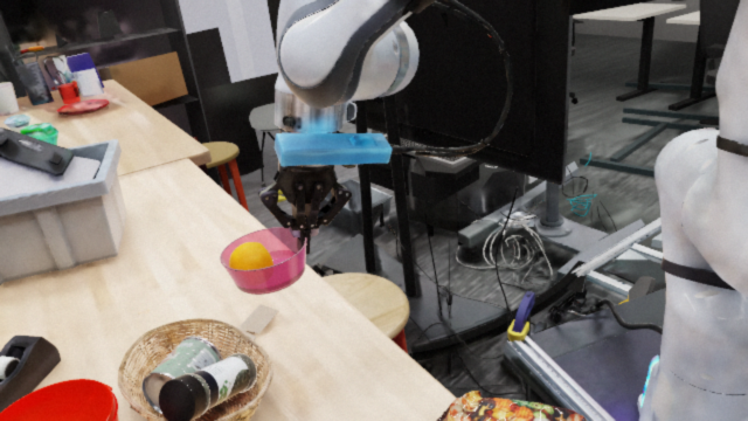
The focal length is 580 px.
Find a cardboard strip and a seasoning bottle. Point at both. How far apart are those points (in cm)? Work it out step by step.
Cardboard strip: pixel (262, 316), depth ≈ 88.2 cm
Seasoning bottle: pixel (224, 385), depth ≈ 66.9 cm
Difference in the image plane ≈ 4.1 cm
Depth difference = 88.2 − 66.9 = 21.3 cm
Straight-line distance = √(difference in the image plane² + depth difference²) = √(4.1² + 21.3²) = 21.7 cm
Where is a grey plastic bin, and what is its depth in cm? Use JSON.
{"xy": [61, 226], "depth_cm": 106.3}
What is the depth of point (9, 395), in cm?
75.4
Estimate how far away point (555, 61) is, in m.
1.51
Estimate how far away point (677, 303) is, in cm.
61.4
